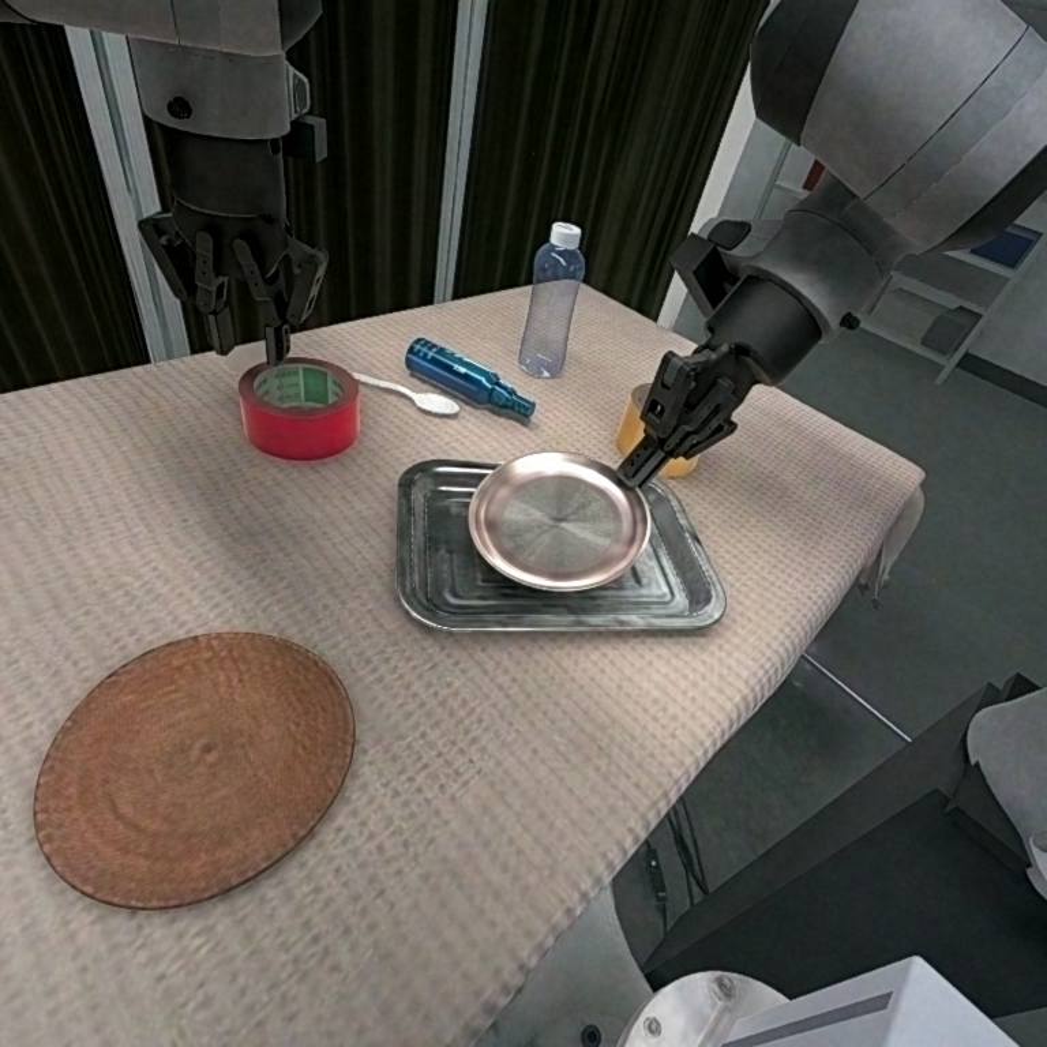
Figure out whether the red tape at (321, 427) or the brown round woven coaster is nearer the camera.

Closer: the brown round woven coaster

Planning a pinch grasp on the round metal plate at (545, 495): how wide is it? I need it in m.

Close to 0.142 m.

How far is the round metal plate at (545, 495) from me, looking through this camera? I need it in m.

Roughly 0.484 m.

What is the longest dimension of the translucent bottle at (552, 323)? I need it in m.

0.144 m.

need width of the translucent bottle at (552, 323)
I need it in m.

roughly 0.051 m

